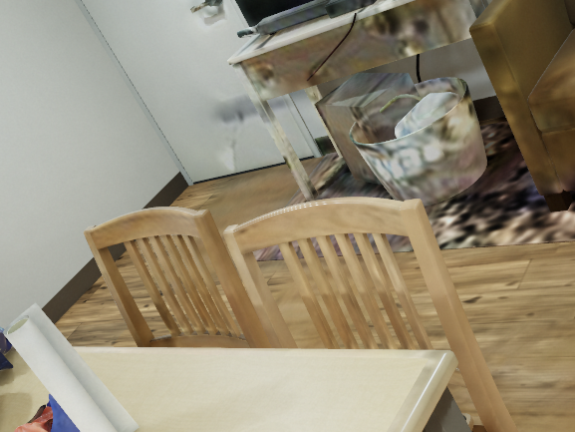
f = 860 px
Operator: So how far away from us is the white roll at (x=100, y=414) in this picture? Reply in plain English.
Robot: 1.37 m, roughly.
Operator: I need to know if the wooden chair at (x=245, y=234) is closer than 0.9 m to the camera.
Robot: No.
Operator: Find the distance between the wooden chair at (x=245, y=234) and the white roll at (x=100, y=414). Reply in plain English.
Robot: I get 0.48 m.
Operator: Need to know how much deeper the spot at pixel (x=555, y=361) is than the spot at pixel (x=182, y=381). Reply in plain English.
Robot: Roughly 0.78 m.
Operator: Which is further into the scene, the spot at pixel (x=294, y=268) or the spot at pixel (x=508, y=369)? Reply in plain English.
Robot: The spot at pixel (x=508, y=369) sits farther back.
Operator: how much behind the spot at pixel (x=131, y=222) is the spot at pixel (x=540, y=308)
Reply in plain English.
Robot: 0.41 m behind.
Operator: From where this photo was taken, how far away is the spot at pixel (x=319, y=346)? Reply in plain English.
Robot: Close to 2.89 m.
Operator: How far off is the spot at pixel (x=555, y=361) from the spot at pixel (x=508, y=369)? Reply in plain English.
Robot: I'd say 0.13 m.
